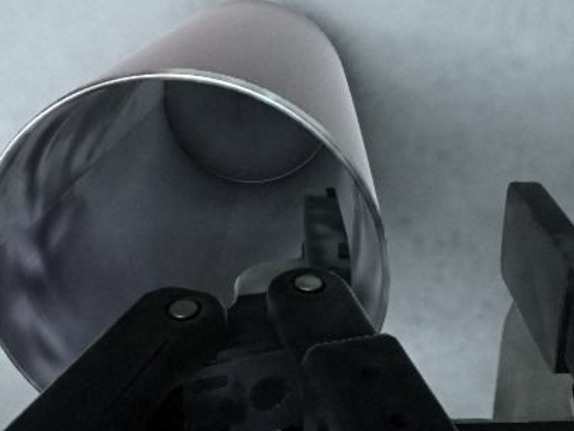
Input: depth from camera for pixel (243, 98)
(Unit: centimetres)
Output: Approximately 29.7 cm.
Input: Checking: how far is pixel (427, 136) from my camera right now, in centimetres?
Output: Approximately 30.8 cm.
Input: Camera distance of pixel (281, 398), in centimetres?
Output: Approximately 12.5 cm.
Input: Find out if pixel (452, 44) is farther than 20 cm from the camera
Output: Yes.
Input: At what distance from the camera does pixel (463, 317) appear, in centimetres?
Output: Approximately 33.7 cm.
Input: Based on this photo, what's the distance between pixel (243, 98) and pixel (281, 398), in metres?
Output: Approximately 0.187 m.
